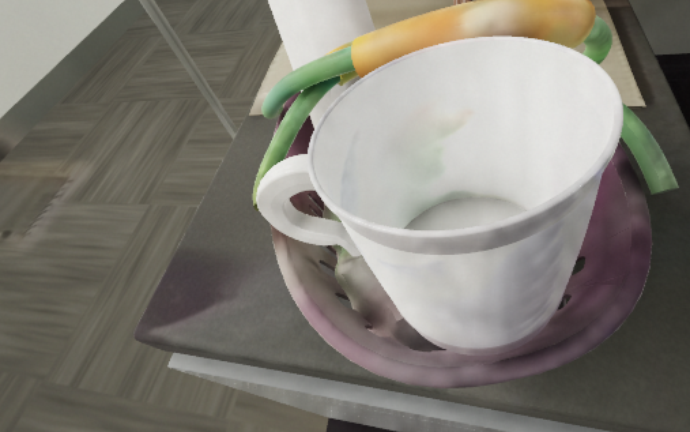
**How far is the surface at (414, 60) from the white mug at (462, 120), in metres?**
0.029 m.

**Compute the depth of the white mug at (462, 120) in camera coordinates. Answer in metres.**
0.124 m.

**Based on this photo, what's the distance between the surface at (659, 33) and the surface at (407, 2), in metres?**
1.038 m.

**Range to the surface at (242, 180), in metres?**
0.322 m.

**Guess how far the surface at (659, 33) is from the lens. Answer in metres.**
0.966 m.

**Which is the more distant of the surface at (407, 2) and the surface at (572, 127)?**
The surface at (407, 2).

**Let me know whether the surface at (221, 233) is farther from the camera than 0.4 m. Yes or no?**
No.

